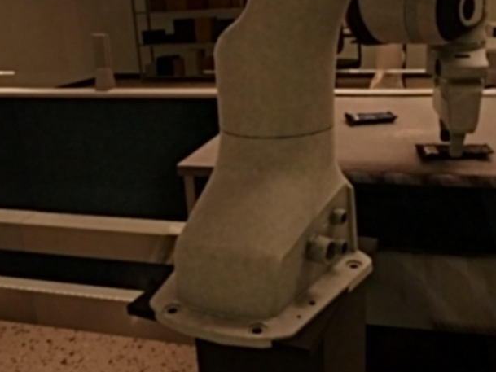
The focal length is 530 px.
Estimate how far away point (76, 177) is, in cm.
183.2
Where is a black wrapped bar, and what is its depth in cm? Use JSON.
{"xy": [475, 150], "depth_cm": 84.6}
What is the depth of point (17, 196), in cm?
192.2
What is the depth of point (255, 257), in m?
0.422
